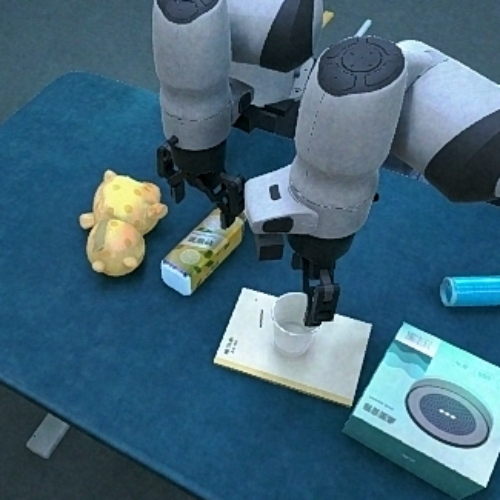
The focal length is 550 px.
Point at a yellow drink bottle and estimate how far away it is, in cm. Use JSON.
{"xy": [180, 260], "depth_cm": 86.8}
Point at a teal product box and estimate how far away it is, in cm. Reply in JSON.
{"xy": [436, 402], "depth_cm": 69.4}
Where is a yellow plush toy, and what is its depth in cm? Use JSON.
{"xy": [120, 219], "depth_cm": 90.8}
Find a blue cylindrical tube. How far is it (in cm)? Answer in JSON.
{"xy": [460, 293], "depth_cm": 83.3}
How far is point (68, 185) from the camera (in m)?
1.063
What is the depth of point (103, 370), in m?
0.831
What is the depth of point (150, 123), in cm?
115.9
